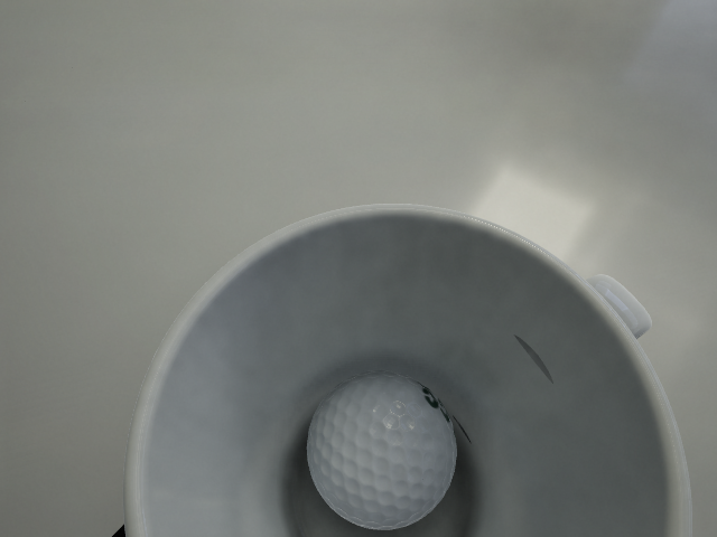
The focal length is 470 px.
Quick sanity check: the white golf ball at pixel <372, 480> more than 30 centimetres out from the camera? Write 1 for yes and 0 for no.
0
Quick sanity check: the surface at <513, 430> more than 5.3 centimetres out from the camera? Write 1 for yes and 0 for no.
1
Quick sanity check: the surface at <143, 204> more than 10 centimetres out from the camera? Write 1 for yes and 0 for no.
1
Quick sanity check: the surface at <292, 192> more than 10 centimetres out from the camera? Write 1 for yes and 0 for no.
1
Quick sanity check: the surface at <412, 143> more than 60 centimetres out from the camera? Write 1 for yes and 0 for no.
0
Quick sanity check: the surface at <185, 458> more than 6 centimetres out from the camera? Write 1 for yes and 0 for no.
1
